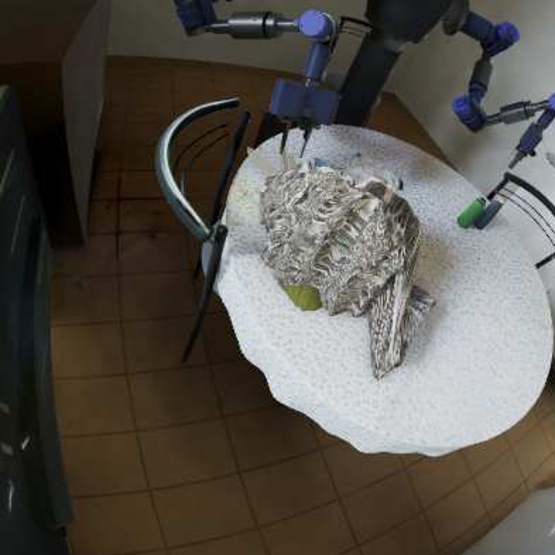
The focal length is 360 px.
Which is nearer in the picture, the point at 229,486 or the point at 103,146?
the point at 229,486

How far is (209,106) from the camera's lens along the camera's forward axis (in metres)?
0.80

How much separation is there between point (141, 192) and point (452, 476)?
1.92 meters

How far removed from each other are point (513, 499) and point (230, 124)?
264.5 centimetres

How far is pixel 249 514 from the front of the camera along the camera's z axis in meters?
1.05

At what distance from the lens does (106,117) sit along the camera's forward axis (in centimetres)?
185.5

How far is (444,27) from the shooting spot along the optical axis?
3.446 feet

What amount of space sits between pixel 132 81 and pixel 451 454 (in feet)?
9.48

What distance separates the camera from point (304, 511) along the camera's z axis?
109.3cm

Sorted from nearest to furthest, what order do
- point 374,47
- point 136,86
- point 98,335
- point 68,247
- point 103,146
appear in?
1. point 374,47
2. point 98,335
3. point 68,247
4. point 103,146
5. point 136,86

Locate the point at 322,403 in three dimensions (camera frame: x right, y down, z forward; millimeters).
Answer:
(75, 222, 607)

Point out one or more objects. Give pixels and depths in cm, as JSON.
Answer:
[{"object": "chair", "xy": [199, 112], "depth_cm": 77.6}, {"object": "patterned cloth", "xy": [329, 225], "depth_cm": 55.1}]

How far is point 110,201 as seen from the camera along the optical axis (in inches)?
61.59

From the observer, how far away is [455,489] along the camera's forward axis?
124.1cm

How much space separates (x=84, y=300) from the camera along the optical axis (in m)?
1.28

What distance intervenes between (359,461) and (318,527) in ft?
1.01

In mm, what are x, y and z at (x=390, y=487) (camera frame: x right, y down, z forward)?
(409, 838, 1204)
